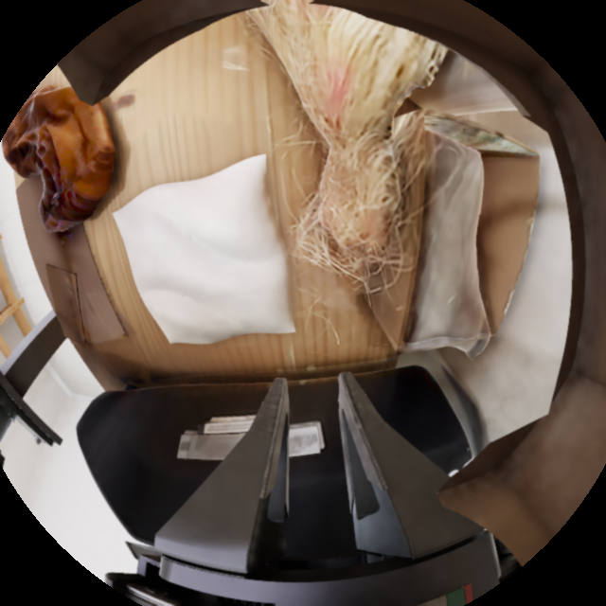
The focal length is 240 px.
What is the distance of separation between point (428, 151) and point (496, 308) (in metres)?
0.13

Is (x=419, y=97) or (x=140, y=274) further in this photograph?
(x=140, y=274)

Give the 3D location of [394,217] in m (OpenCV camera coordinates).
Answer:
(0.050, -0.047, 0.116)

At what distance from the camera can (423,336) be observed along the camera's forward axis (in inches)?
5.47

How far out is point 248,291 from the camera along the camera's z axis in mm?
178

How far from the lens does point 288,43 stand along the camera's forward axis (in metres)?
0.07

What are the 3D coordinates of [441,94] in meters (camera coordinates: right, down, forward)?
(0.083, -0.125, 0.084)

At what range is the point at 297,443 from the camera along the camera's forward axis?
0.16 meters

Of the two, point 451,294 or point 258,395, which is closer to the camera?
point 451,294

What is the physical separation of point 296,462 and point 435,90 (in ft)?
0.87

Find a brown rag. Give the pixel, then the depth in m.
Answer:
(78, 159), 0.088 m

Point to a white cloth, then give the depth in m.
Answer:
(177, 258), 0.159 m

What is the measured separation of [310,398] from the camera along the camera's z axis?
198 millimetres

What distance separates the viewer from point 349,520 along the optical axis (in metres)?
0.10

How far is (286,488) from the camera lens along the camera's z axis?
7.2 centimetres

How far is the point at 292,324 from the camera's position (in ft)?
0.67

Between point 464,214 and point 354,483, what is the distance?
15.0 cm

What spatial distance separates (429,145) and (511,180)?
8.9 cm

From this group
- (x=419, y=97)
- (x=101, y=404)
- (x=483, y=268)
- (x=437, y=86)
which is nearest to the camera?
(x=437, y=86)
